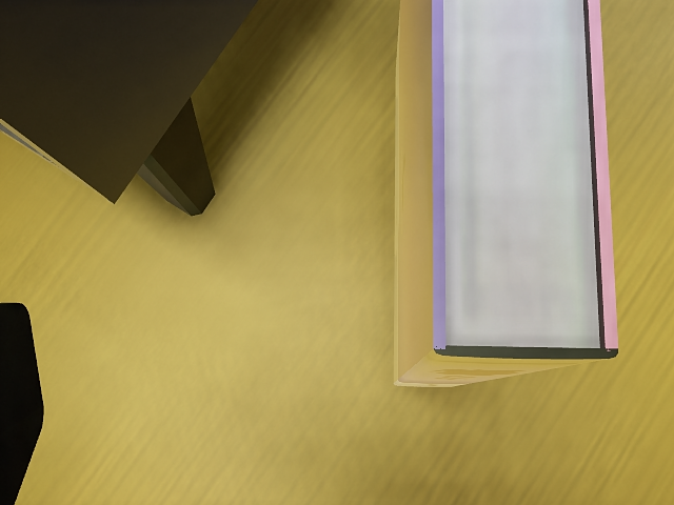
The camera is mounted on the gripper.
Between the surface at (7, 496) and the book at pixel (507, 118), the one lying at greater depth is the book at pixel (507, 118).
The z-distance from the camera to the surface at (467, 88) is 128mm.
The distance of the surface at (447, 277) from the book at pixel (507, 118) is about 30mm.
In camera coordinates, the surface at (472, 115) has a depth of 127mm.
The camera depth at the surface at (487, 316) is 120mm.
